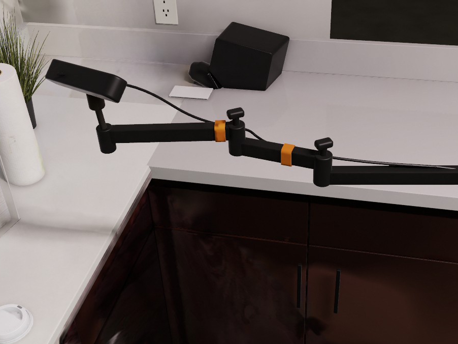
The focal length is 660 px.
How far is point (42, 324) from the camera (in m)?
1.230
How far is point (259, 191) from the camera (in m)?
1.619
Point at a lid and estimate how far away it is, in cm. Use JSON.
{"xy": [11, 320], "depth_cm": 121.7}
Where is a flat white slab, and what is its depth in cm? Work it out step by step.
Pixel: (188, 92)
Opposite edges: (171, 91), (210, 94)
Apparent span = √((210 − 171)² + (94 − 91)²) = 39 px
True span ≈ 11.6 cm
Distance = focal length × true span / apparent span = 660 × 11.6 / 39 = 196.3 cm
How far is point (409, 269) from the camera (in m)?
1.658
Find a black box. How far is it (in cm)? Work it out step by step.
Pixel: (242, 65)
Opposite edges: (240, 89), (255, 27)
Apparent span = √((255 − 240)² + (89 − 27)²) = 64 px
True span ≈ 18.1 cm
Distance = focal length × true span / apparent span = 660 × 18.1 / 64 = 186.7 cm
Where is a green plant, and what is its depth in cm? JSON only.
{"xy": [24, 82], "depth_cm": 165.1}
